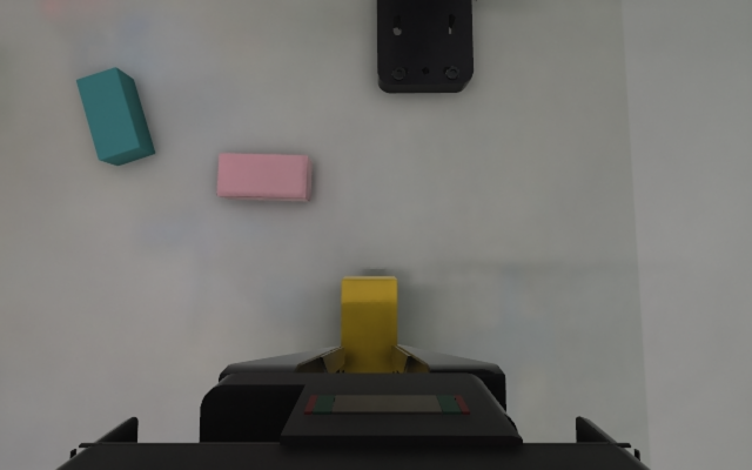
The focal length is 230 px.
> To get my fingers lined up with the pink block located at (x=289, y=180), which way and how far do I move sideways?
left: 6 centimetres
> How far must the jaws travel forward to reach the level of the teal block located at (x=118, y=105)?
2 centimetres
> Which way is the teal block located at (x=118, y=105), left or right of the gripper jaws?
left
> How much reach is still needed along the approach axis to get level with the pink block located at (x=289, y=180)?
2 centimetres
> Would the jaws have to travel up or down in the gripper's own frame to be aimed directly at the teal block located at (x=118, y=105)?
up
